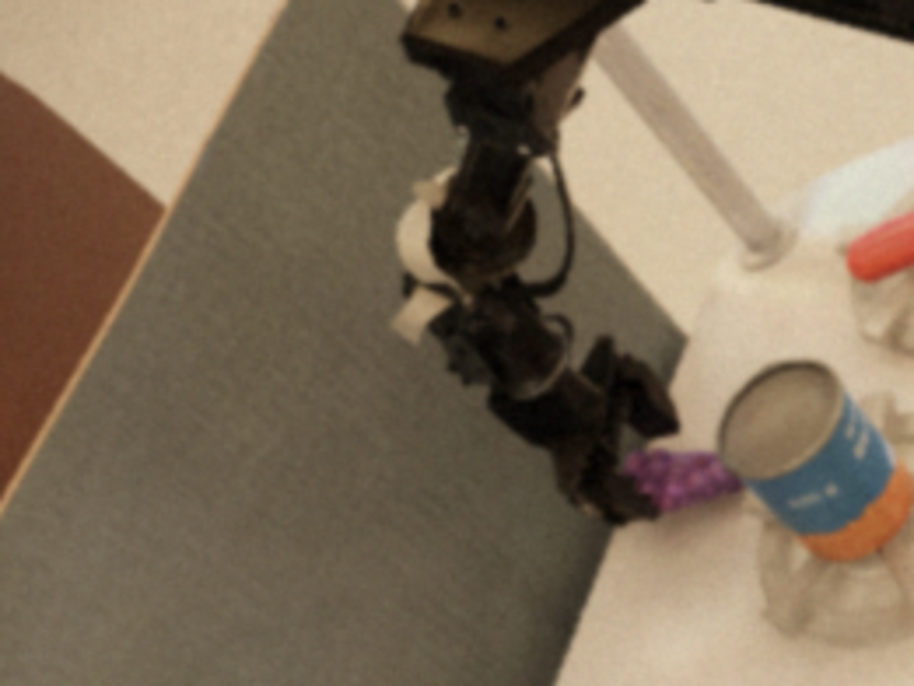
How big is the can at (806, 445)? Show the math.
Actual size ≈ 10.1 cm
Edge pixels: (742, 382), (896, 535)
Size in the image = sqrt((896 - 742)^2 + (535 - 382)^2) = 217 px
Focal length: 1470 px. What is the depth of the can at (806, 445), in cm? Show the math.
Distance = focal length * actual size / size in the image = 1470 * 10.1 / 217 = 68.4 cm
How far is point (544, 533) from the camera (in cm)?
88.4
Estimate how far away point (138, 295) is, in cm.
66.4
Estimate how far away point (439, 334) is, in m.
0.708
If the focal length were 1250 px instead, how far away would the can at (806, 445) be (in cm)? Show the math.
Distance = focal length * actual size / size in the image = 1250 * 10.1 / 217 = 58.2 cm
